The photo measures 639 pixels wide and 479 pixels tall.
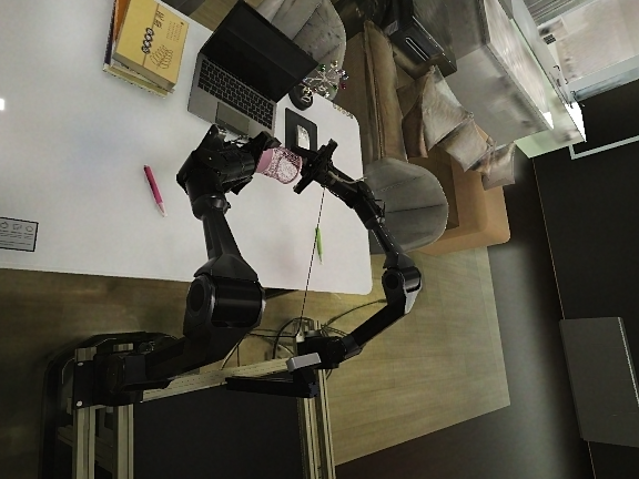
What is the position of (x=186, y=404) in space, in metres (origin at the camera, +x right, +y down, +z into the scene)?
(-0.313, 0.388, 0.889)

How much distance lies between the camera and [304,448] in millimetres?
1109

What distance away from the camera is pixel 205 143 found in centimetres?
75.7

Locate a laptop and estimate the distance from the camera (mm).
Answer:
(259, 69), 1148 mm

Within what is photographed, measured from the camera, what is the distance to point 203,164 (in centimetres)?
62.3

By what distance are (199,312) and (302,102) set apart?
1.039 meters

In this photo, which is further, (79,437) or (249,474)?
(249,474)

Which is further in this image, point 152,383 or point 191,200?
point 152,383

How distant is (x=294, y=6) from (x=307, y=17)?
0.075m

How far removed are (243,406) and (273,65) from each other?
97.6 centimetres

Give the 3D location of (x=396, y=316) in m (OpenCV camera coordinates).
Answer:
(0.191, 0.191, 0.950)

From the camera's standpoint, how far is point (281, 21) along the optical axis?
1.363 m

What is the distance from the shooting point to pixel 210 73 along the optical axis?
1.085m

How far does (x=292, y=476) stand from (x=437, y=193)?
4.250 feet

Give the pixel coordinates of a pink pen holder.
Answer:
(263, 169)

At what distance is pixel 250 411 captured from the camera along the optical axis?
1008 millimetres

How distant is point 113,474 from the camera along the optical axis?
75.2 centimetres

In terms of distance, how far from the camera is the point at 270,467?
1018 millimetres

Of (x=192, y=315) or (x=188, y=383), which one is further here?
(x=188, y=383)

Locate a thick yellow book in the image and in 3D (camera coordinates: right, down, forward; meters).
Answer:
(142, 30), at (-0.422, -0.499, 0.895)
